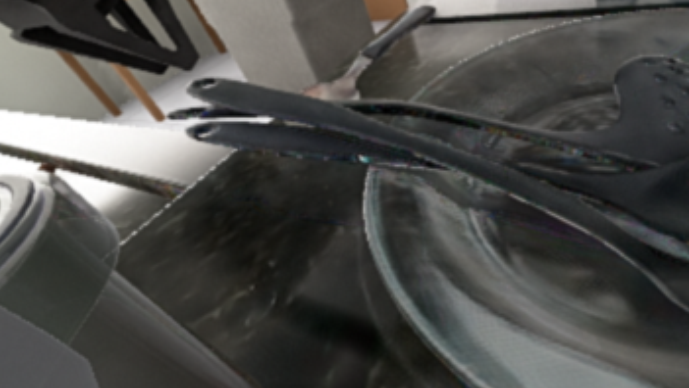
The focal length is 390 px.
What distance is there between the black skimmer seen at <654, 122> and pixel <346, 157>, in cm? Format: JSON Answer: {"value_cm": 13}
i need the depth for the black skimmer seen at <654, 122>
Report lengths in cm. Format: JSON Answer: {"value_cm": 14}
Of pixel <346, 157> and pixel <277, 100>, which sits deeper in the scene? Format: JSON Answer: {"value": "pixel <277, 100>"}
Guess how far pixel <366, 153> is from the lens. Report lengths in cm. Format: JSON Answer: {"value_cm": 16}
